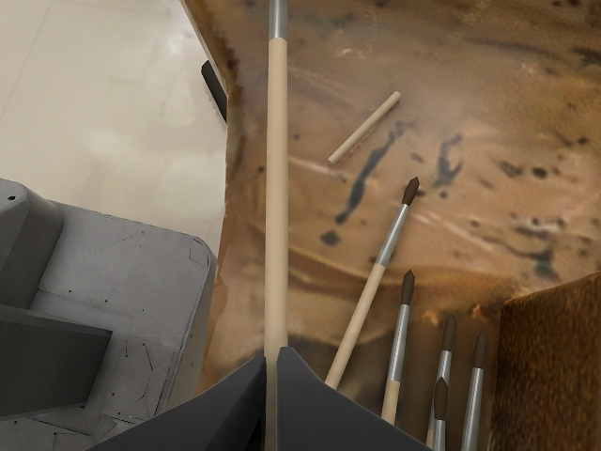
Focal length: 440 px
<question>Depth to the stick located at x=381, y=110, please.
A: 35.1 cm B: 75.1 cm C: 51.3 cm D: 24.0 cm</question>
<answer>D: 24.0 cm</answer>
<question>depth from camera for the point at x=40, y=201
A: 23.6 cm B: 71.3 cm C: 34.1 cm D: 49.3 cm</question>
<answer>B: 71.3 cm</answer>
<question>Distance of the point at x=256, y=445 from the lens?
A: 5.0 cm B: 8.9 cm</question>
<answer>B: 8.9 cm</answer>
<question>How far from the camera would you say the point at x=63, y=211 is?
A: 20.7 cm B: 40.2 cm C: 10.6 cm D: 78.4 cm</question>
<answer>D: 78.4 cm</answer>
